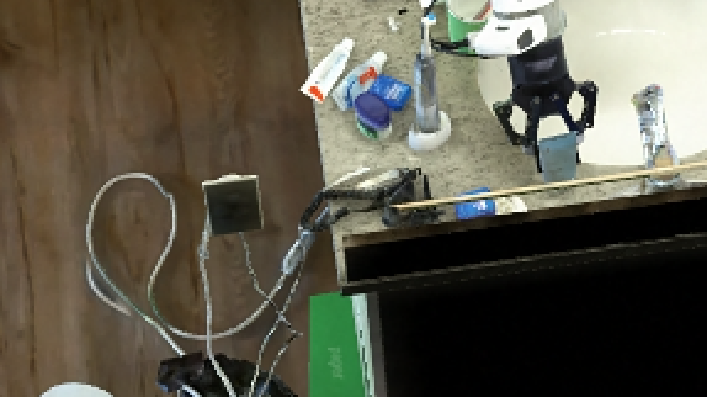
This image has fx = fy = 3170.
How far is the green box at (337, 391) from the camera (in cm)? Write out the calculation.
Physical size ≈ 7.7 cm
Opposite edges: (310, 395), (364, 388)
Apparent size = √((364 - 310)² + (395 - 388)²) = 54 px
Distance = focal length · physical size / apparent size = 3170 · 7.7 / 54 = 452.0 cm
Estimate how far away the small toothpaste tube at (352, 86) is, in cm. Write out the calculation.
Physical size ≈ 8.0 cm
Opposite edges: (337, 104), (375, 62)
Apparent size = √((375 - 337)² + (104 - 62)²) = 57 px
Distance = focal length · physical size / apparent size = 3170 · 8.0 / 57 = 444.9 cm
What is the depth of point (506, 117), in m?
4.122
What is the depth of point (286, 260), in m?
5.135
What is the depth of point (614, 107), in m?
4.449
